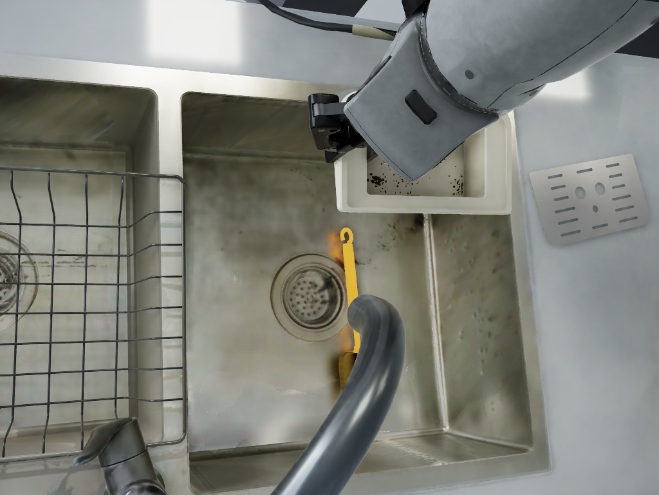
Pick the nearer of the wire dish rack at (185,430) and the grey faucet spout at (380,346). grey faucet spout
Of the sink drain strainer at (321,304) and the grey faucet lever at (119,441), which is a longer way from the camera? sink drain strainer
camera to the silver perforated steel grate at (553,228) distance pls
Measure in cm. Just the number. 78.3
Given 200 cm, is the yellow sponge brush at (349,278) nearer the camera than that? yes
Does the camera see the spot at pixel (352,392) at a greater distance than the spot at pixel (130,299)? no
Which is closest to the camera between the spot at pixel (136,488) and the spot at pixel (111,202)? spot at pixel (136,488)
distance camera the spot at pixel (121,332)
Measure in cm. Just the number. 75.3
